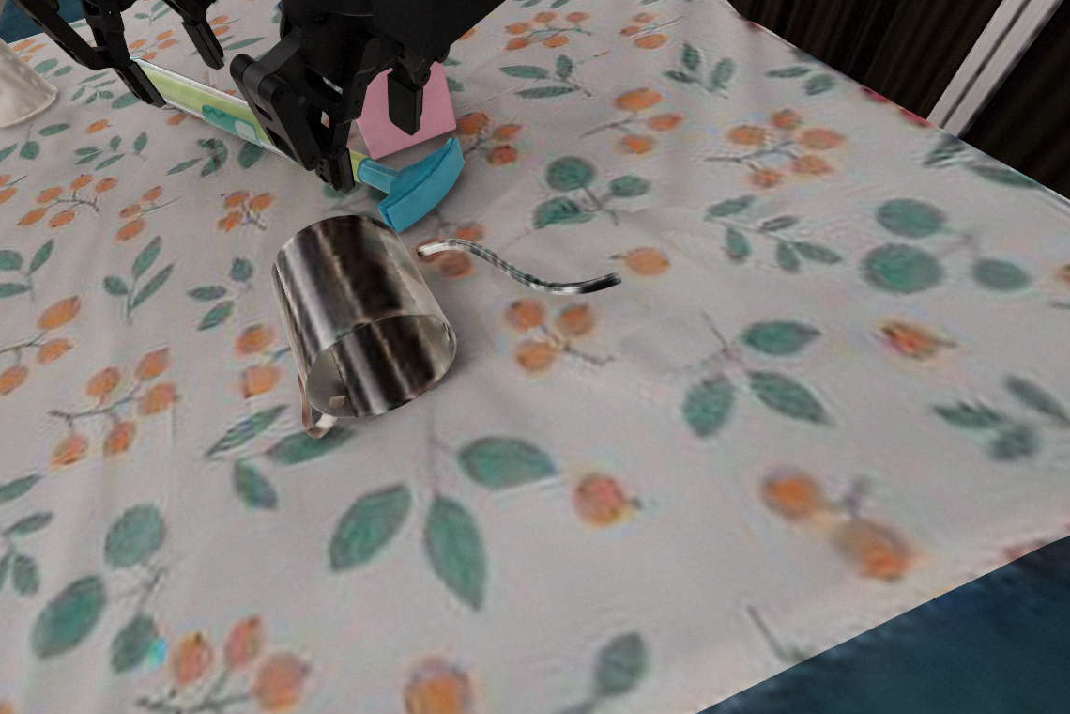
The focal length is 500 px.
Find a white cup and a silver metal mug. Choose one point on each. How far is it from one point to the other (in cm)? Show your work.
White cup: pixel (1, 104), depth ~ 50.4 cm
Silver metal mug: pixel (363, 308), depth ~ 21.0 cm
Gap across the image ~ 48.3 cm
Depth gap = 50.4 - 21.0 = 29.4 cm
Total distance = sqrt(gap across the image**2 + depth gap**2) = sqrt(48.3**2 + 29.4**2) = 56.5 cm
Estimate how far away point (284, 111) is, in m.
0.222
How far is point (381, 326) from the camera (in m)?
0.294
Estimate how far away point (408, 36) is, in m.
0.167
